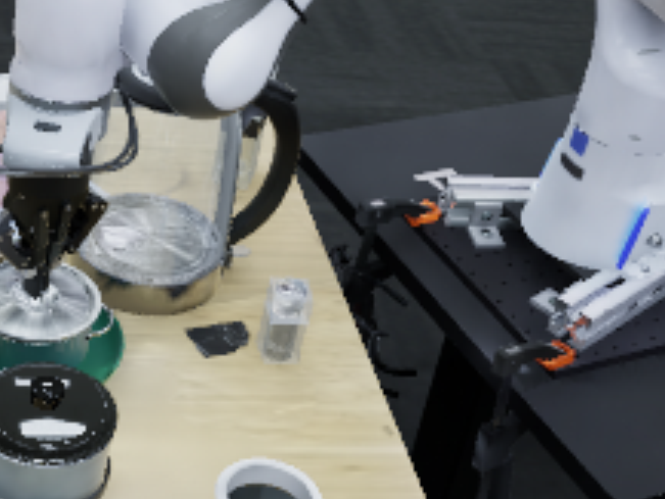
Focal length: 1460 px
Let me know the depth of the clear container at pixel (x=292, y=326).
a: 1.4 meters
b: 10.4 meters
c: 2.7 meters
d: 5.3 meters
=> a: 1.4 meters
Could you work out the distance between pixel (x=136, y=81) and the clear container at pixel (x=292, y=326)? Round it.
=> 0.3 meters
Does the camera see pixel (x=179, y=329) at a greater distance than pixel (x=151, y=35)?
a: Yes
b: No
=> a: Yes
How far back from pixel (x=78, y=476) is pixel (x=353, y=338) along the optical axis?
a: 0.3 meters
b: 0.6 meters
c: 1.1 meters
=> a: 0.3 meters
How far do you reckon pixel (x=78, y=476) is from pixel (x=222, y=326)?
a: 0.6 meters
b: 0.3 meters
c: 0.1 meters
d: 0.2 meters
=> b: 0.3 meters
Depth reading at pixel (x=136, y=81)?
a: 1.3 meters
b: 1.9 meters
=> a: 1.3 meters
